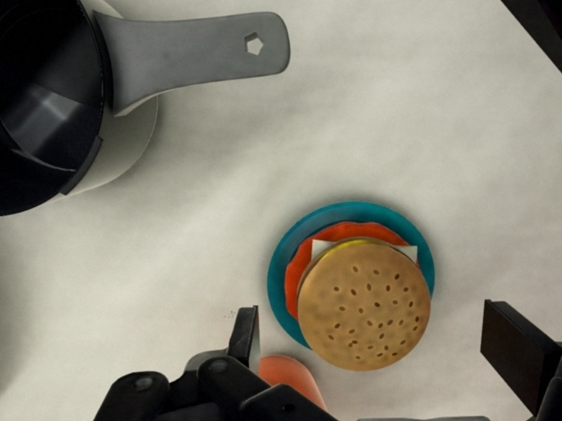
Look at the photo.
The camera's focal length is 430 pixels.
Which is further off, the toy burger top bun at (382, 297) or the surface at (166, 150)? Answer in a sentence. In this photo, of the toy burger top bun at (382, 297) and the surface at (166, 150), the more distant one is the surface at (166, 150).
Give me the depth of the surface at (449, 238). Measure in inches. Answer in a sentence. From the viewpoint of this photo, the surface at (449, 238) is 10.2 inches away.
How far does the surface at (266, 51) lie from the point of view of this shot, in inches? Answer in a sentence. The camera's distance to the surface at (266, 51) comes out to 6.8 inches.
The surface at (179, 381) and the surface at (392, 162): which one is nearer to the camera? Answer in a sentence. Of the surface at (179, 381) and the surface at (392, 162), the shallower in depth is the surface at (179, 381).
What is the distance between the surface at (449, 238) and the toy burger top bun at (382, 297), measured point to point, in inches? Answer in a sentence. The surface at (449, 238) and the toy burger top bun at (382, 297) are 3.4 inches apart.
